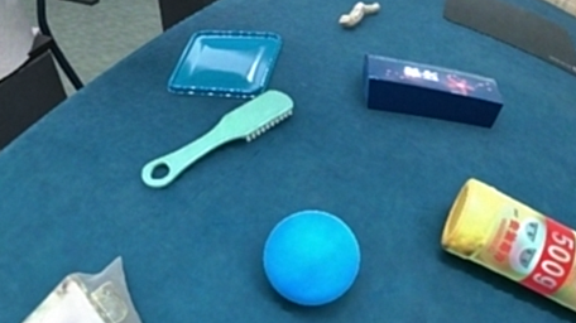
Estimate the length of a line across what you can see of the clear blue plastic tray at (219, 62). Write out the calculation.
Physical span ~ 11.5 cm
Endpoints: (179, 60), (273, 66)
Span in pixels = sqrt((273 - 179)**2 + (66 - 60)**2) = 94 px
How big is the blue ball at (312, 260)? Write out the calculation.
Physical span ~ 6.1 cm
Endpoints: (312, 210), (312, 305)
Span in pixels = 305 - 210 = 95 px
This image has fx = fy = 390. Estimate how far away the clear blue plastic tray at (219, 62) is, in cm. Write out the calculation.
Depth = focal length * physical span / span in pixels = 390 * 11.5 / 94 = 47.7 cm
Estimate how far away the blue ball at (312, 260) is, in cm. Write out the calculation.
Depth = focal length * physical span / span in pixels = 390 * 6.1 / 95 = 25.0 cm
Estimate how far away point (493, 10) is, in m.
0.599
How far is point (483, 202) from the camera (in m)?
0.246
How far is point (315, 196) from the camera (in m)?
0.330
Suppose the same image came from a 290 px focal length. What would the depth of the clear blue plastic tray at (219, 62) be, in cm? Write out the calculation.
Depth = focal length * physical span / span in pixels = 290 * 11.5 / 94 = 35.5 cm
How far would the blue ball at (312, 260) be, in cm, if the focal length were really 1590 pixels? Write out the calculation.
Depth = focal length * physical span / span in pixels = 1590 * 6.1 / 95 = 102.1 cm
